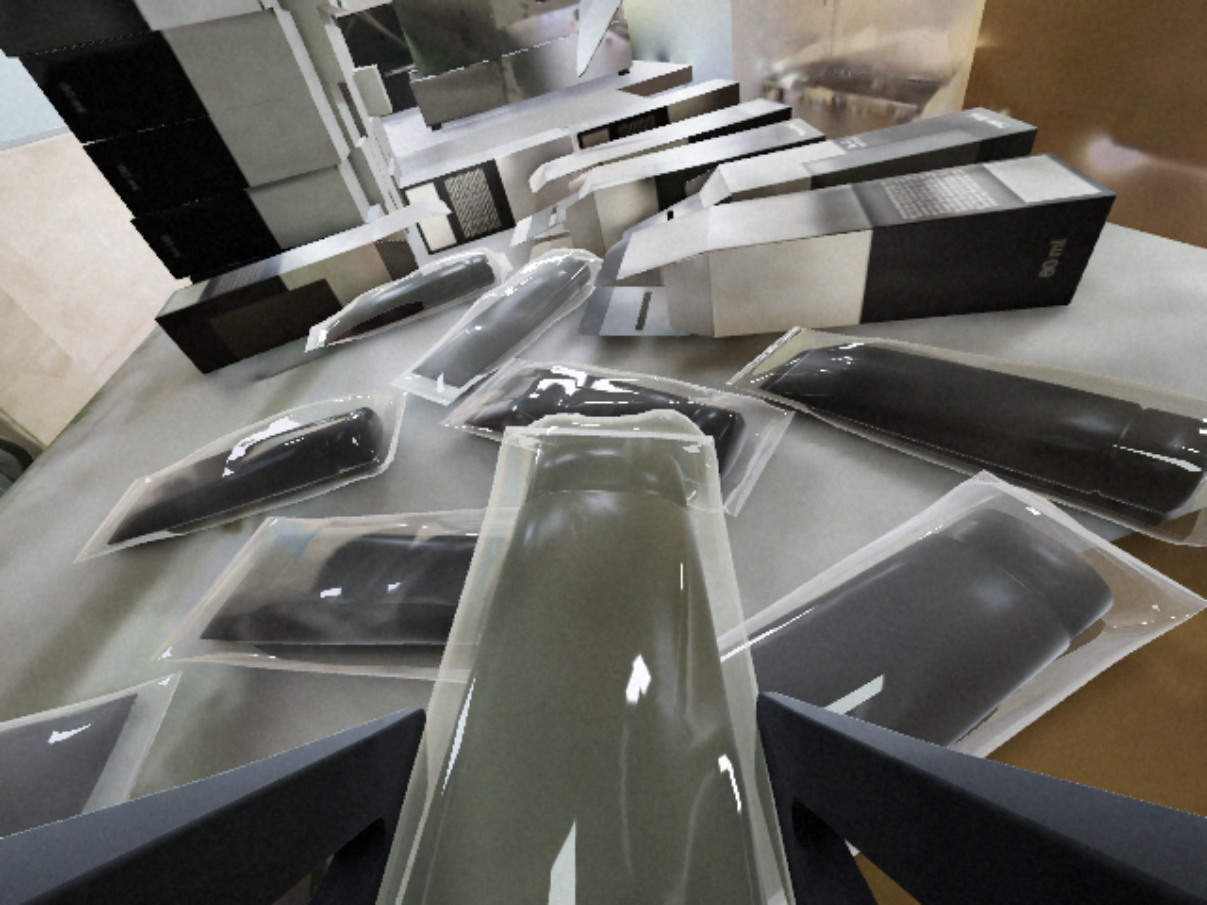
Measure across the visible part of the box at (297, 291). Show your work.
Actual span ~ 19.0 cm
Opposite edges: (171, 339), (412, 249)
Span in pixels = sqrt((412 - 171)**2 + (339 - 249)**2) = 257 px
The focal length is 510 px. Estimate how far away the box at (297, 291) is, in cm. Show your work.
Depth = focal length * actual span / span in pixels = 510 * 19.0 / 257 = 37.7 cm
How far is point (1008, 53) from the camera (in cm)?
101.0
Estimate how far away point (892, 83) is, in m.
1.373
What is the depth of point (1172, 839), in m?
0.027
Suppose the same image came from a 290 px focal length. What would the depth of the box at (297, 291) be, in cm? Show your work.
Depth = focal length * actual span / span in pixels = 290 * 19.0 / 257 = 21.4 cm
